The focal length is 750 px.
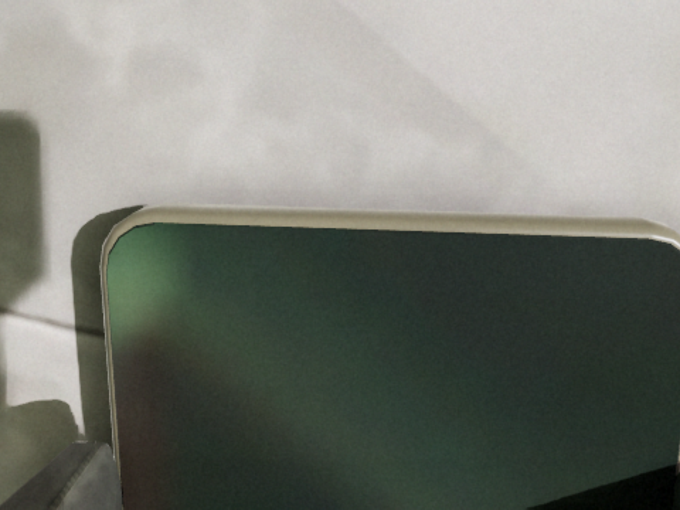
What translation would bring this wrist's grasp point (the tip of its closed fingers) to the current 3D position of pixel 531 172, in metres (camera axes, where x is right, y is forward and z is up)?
(0.022, 0.008, 0.043)

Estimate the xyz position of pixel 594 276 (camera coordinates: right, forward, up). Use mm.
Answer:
(31, 91, -3)

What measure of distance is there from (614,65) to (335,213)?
46 mm

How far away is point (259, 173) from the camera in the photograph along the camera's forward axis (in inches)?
4.40

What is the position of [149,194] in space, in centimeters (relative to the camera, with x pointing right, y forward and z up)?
(-2.9, 11.4, 0.9)

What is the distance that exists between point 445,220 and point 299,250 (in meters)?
0.019

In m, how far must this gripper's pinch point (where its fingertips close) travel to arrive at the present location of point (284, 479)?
0.014

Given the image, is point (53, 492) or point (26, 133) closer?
point (53, 492)

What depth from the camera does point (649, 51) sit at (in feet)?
0.341

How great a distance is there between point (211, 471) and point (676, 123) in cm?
8.2

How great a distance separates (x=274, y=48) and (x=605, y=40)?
4.7 centimetres

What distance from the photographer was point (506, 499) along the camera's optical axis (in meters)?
0.100

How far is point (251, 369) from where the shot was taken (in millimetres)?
99

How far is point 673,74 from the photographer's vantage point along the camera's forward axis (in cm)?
10.5

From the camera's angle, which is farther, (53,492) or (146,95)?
(146,95)

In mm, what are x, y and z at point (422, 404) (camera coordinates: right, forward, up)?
(11, 98, -20)

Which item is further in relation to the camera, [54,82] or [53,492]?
[54,82]

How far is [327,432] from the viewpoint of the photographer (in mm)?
100

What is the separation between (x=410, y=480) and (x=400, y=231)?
0.034 metres

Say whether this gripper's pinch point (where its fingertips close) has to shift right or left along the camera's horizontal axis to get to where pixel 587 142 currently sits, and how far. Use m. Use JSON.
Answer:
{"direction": "right", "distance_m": 0.029}

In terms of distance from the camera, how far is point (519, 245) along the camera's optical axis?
0.091 meters

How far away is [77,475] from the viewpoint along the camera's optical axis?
9.1 centimetres

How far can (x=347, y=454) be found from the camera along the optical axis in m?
0.101

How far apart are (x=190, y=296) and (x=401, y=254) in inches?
1.10
